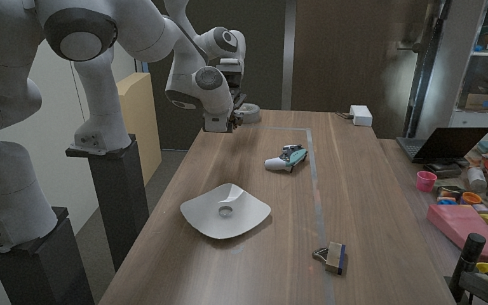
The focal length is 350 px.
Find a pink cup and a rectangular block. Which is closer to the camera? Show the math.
Pink cup: pixel (426, 184), depth ≈ 130.1 cm
Rectangular block: pixel (333, 251), depth ≈ 83.6 cm
Comparison: 83.6 < 130.1
Closer: rectangular block
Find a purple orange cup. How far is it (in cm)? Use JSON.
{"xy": [473, 197], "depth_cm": 122.2}
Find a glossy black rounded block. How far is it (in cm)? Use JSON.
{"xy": [445, 168], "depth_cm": 140.9}
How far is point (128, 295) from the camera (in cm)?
75.6
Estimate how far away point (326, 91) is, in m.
2.830
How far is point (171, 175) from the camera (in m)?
2.873
